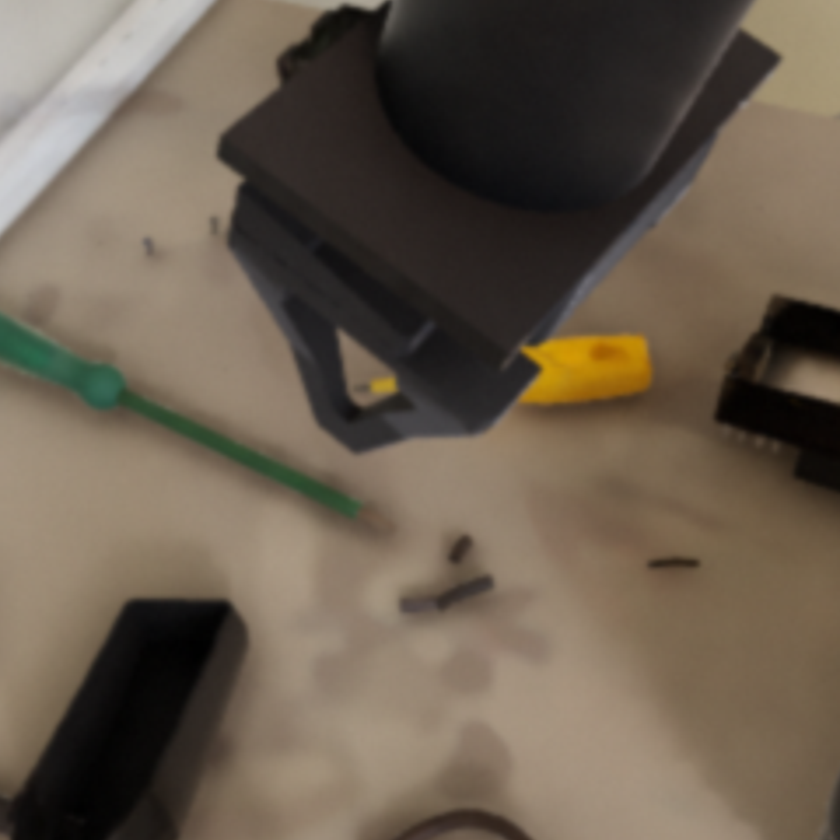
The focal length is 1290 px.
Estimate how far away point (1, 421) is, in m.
0.56
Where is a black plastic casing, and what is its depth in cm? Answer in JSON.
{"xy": [134, 778], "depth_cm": 43.9}
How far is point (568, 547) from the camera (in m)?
0.47
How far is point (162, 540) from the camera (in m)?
0.50
